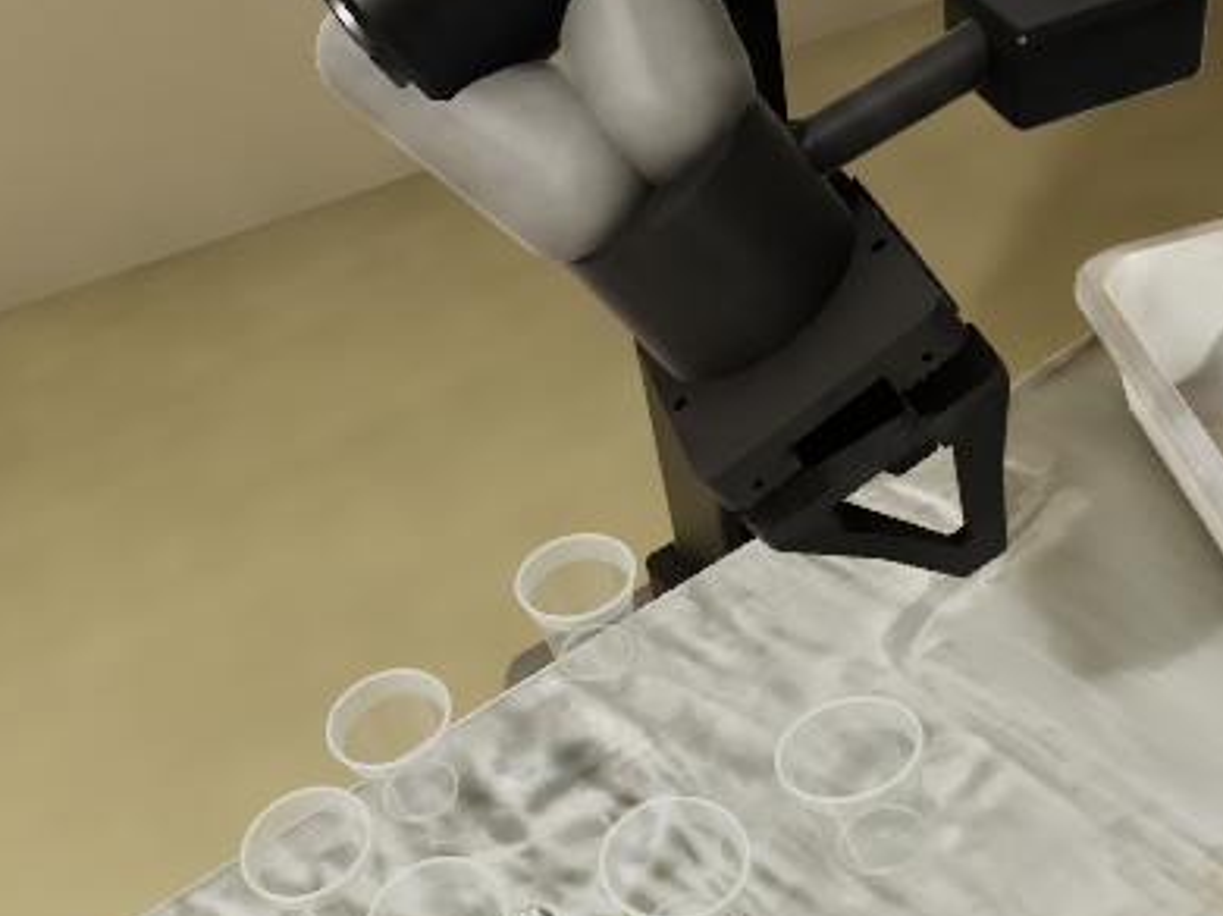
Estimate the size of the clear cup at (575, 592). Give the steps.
True size ≈ 5.7 cm
Edges: (575, 534), (575, 677)
Size in the image = 677 − 534 = 143 px
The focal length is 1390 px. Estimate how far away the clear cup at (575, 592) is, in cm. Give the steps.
Distance from the camera = focal length × true size ÷ size in the image = 1390 × 5.7 ÷ 143 = 55.4 cm
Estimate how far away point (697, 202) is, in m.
0.293
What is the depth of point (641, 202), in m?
0.302
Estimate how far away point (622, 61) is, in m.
0.288
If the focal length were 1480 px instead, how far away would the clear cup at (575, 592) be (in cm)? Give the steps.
Distance from the camera = focal length × true size ÷ size in the image = 1480 × 5.7 ÷ 143 = 59.0 cm
